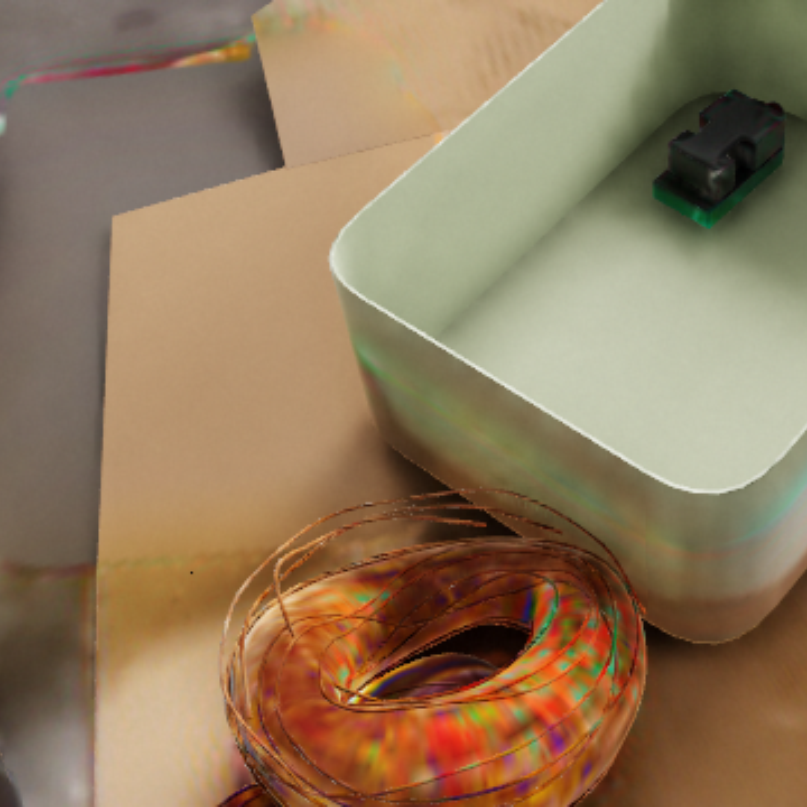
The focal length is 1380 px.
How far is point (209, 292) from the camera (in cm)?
44.4
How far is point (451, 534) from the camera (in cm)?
37.7
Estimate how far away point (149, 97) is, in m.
0.516
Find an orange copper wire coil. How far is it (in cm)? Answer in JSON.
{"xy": [317, 626], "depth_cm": 31.6}
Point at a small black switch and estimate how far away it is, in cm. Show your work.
Position in the image: (700, 169)
Edges: (666, 205), (779, 103)
Size in pixels = √((779 - 666)² + (205 - 103)²) = 152 px
Physical size ≈ 4.9 cm
Distance from the camera = focal length × physical size / size in pixels = 1380 × 4.9 / 152 = 44.5 cm
